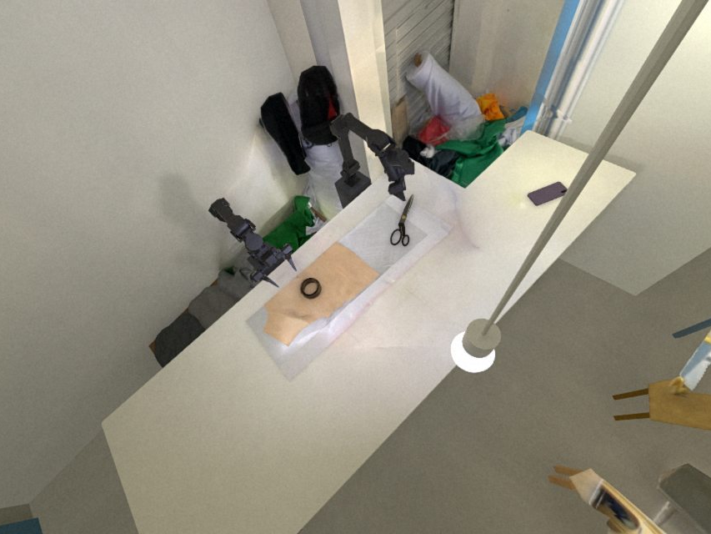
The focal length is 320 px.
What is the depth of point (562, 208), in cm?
17.8
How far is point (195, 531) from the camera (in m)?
1.130
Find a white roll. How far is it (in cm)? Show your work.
Location: (426, 76)
Edges: (411, 61), (465, 119)
Size in pixels = √((465 − 411)² + (119 − 61)²) = 79 px
True size ≈ 59.3 cm
Depth = focal length × true size / size in pixels = 320 × 59.3 / 79 = 240.2 cm
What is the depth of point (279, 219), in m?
2.649
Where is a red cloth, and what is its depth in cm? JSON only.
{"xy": [431, 127], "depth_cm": 257.0}
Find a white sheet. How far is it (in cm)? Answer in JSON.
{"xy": [367, 235], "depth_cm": 151.6}
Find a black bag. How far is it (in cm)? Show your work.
Location: (316, 88)
Edges: (299, 108), (339, 104)
Size in pixels = √((339 − 299)² + (108 − 104)²) = 40 px
True size ≈ 23.6 cm
Depth = focal length × true size / size in pixels = 320 × 23.6 / 40 = 188.8 cm
